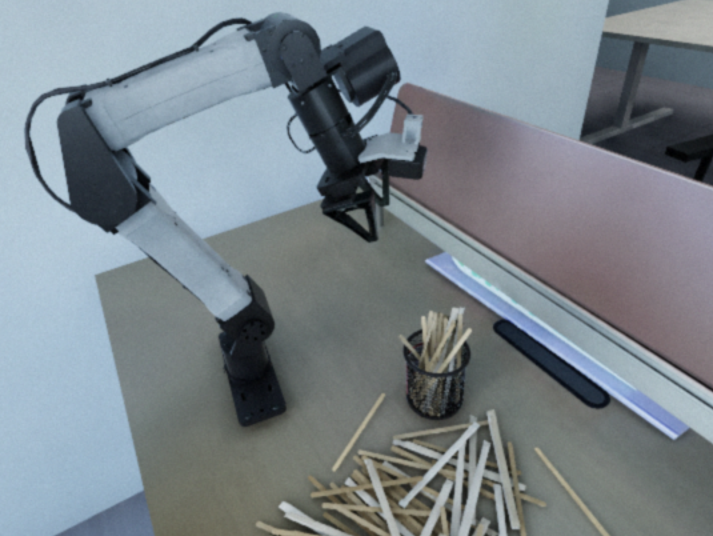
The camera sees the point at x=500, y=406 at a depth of 688 millimeters.
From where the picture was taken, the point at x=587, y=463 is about 612 millimeters away.
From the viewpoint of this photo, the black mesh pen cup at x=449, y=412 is 681 millimeters away.
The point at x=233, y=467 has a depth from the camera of 635 millimeters.
